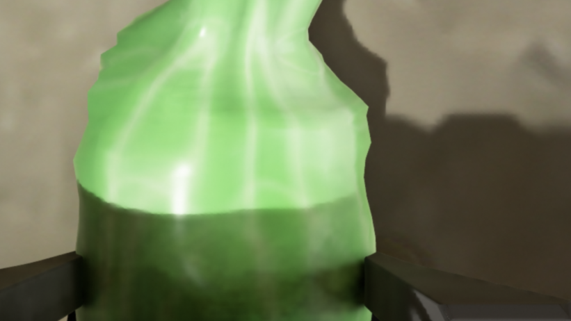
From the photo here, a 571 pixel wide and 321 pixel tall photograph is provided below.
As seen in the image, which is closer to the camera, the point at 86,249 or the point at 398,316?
the point at 398,316

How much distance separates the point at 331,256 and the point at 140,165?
38 mm

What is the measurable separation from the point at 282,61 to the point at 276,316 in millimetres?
47

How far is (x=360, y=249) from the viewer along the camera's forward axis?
150mm

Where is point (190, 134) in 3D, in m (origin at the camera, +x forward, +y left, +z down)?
(0.133, 0.016, -0.004)

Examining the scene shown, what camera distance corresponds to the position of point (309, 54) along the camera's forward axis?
152 mm

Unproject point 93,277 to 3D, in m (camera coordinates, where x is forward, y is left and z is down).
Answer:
(0.146, 0.036, 0.022)

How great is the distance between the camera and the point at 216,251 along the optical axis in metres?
0.135

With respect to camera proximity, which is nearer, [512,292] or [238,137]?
[512,292]

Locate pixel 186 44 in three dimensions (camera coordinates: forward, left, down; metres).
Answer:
(0.140, 0.018, -0.021)

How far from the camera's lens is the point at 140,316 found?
13.8 cm

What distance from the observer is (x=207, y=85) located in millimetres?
138

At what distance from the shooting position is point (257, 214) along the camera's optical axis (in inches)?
5.39

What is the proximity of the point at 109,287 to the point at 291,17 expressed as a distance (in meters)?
0.060

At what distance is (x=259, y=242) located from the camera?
0.447ft

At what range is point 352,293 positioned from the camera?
146mm

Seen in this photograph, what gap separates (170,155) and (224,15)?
0.027m

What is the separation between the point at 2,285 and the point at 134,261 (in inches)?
1.09

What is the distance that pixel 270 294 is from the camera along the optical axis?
13.6cm

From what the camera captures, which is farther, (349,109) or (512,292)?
(349,109)

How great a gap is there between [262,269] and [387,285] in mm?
21
